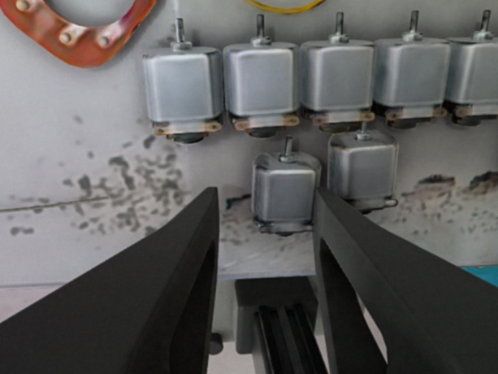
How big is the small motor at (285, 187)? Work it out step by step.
True size ≈ 3.0 cm
Opposite edges: (284, 237), (288, 134)
Apparent size = √((288 − 284)² + (237 − 134)²) = 103 px
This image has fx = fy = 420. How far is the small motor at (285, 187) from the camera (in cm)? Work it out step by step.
Depth = focal length × true size ÷ apparent size = 420 × 3.0 ÷ 103 = 12.2 cm
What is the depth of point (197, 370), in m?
0.093
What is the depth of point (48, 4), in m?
0.100
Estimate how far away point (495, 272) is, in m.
0.667
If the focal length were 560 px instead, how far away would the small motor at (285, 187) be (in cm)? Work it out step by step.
Depth = focal length × true size ÷ apparent size = 560 × 3.0 ÷ 103 = 16.3 cm
